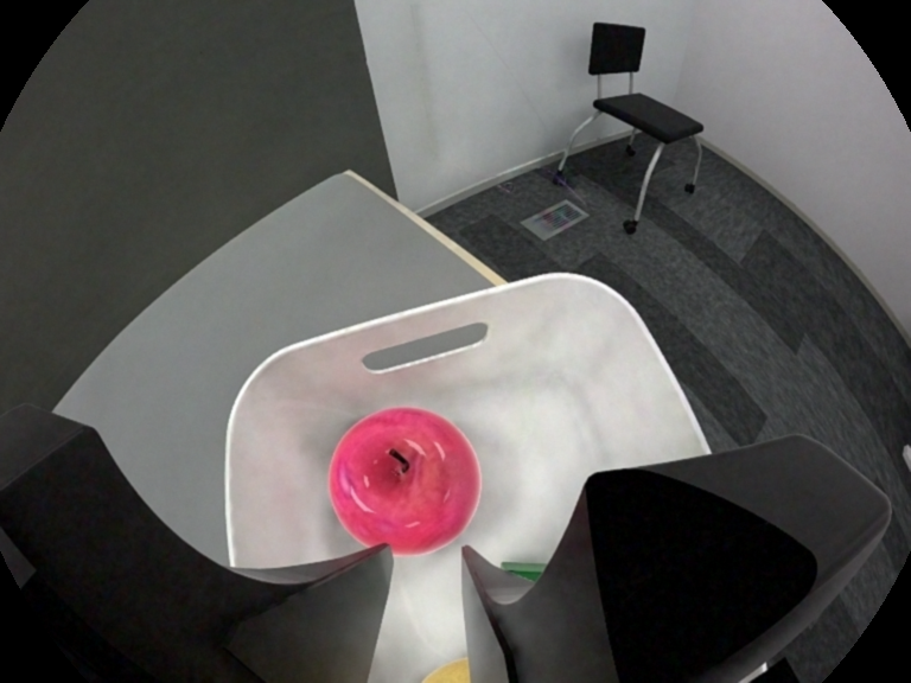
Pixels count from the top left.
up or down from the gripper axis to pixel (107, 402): down
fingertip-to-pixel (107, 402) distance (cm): 42.8
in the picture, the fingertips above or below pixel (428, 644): above
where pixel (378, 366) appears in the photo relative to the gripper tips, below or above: above
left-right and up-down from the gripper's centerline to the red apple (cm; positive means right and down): (-1.2, -0.2)
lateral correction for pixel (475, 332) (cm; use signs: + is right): 2.5
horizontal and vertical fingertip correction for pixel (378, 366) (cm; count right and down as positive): (-4.8, -1.0)
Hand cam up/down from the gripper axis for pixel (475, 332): up
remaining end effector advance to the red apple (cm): 4.9
